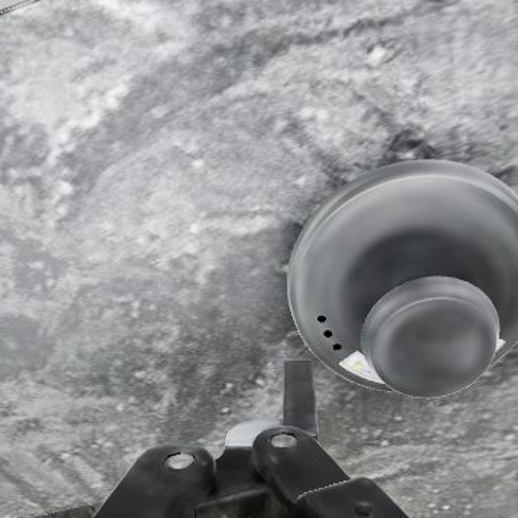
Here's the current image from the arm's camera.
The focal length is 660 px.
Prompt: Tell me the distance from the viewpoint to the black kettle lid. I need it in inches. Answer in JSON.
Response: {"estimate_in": 7.7}

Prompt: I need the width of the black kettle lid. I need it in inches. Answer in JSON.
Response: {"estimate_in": 3.1}

